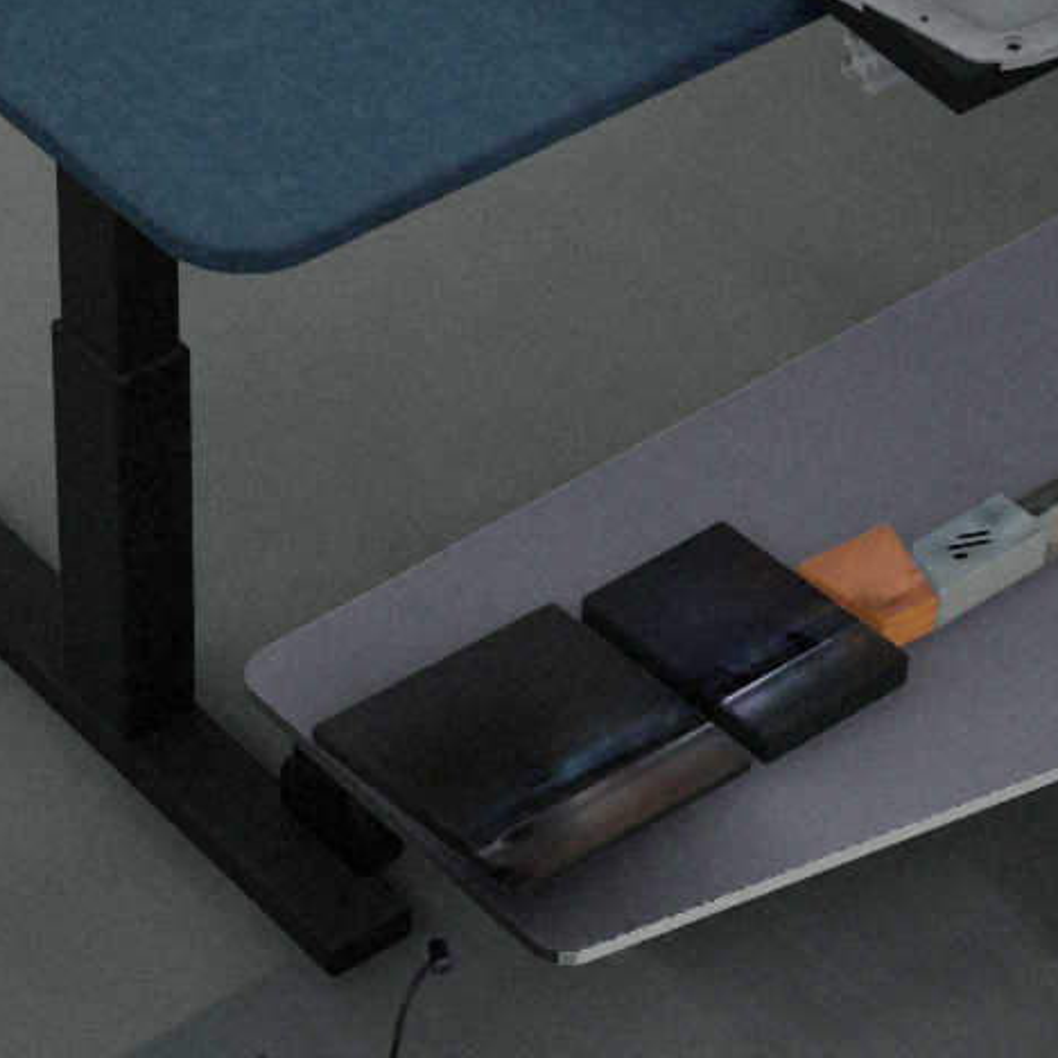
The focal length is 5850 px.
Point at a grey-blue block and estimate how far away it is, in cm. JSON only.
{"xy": [970, 570], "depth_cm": 392.9}
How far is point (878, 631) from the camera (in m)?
3.905
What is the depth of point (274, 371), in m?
4.384
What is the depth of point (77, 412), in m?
3.886
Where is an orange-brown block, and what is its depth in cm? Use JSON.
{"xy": [876, 559], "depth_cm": 393.7}
